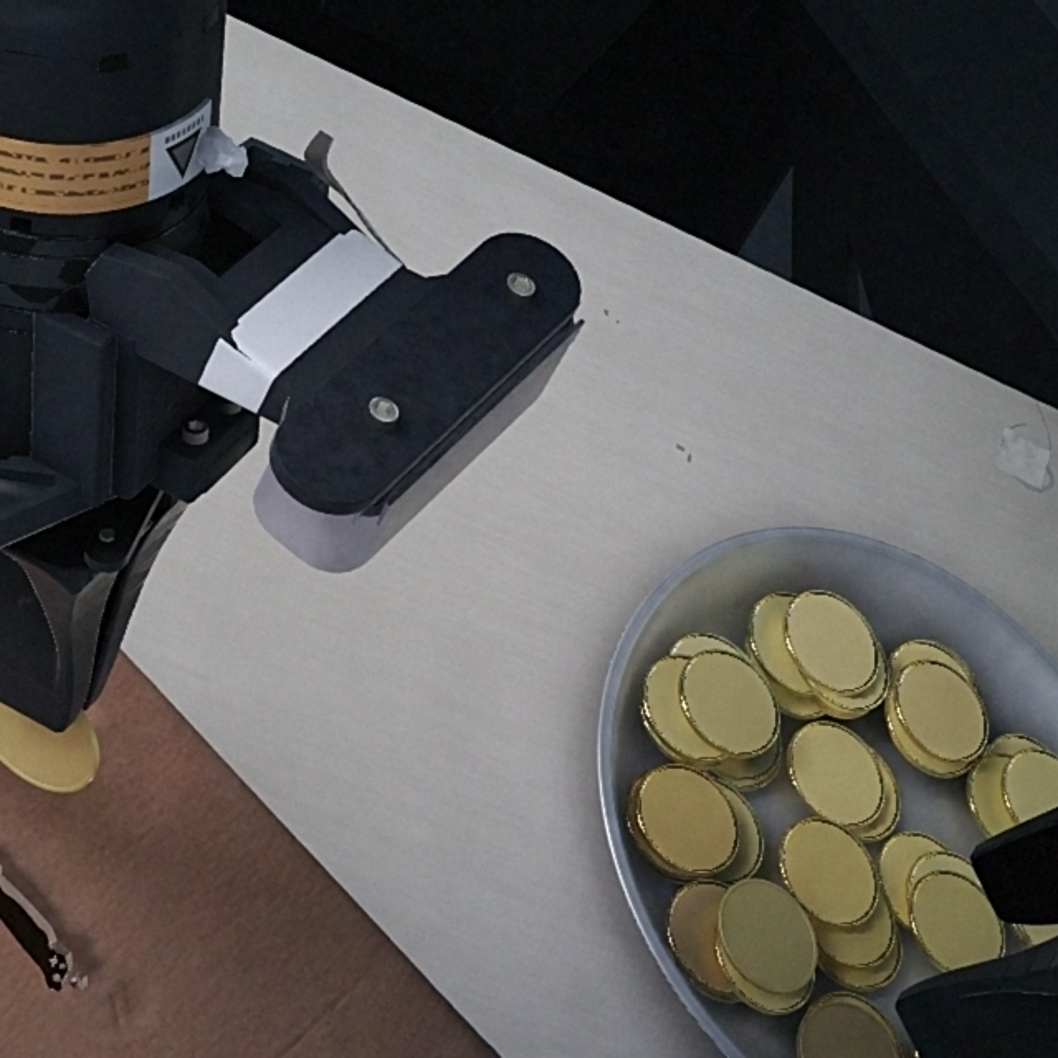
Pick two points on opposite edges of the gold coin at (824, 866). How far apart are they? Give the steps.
Real size ≈ 3.4 cm
Opposite edges: (790, 826), (867, 918)
Size in the image = √((867 − 790)² + (918 − 826)²) = 120 px
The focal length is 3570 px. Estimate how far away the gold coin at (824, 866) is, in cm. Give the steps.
Distance from the camera = focal length × real size ÷ size in the image = 3570 × 3.4 ÷ 120 = 101.2 cm
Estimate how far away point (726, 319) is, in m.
1.113
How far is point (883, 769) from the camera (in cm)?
105.2
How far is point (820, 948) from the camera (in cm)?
100.5
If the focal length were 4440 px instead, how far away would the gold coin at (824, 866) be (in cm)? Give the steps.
Distance from the camera = focal length × real size ÷ size in the image = 4440 × 3.4 ÷ 120 = 125.8 cm
